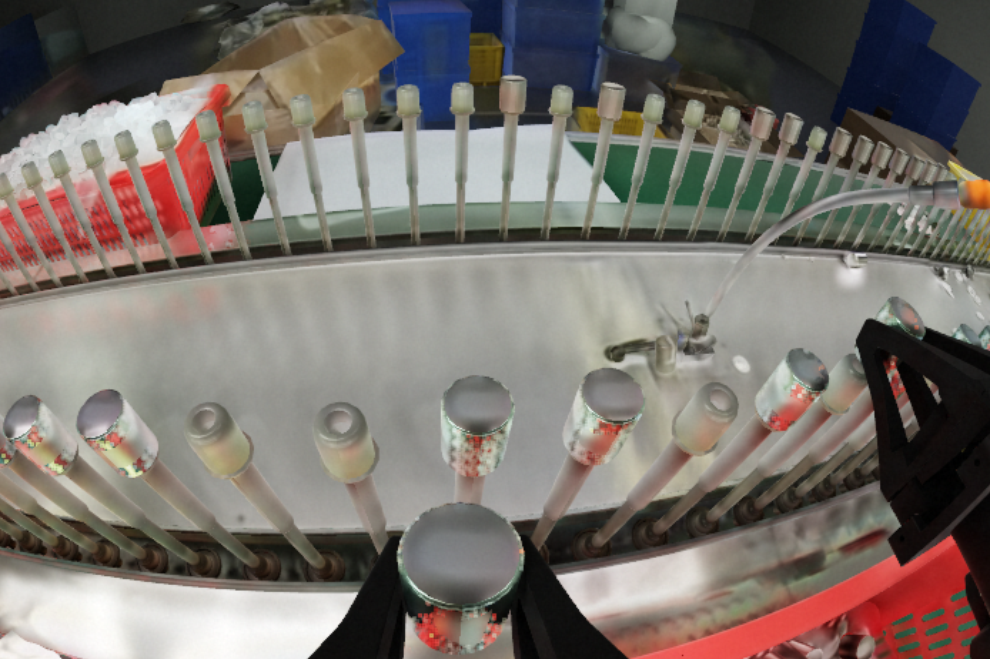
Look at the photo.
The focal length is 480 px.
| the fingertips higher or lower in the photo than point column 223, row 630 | higher |
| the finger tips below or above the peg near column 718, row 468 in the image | below |
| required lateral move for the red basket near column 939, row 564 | right |
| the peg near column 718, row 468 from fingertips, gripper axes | right by 154 mm, down by 79 mm, forward by 106 mm |
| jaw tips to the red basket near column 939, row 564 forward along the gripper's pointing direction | 28 mm |
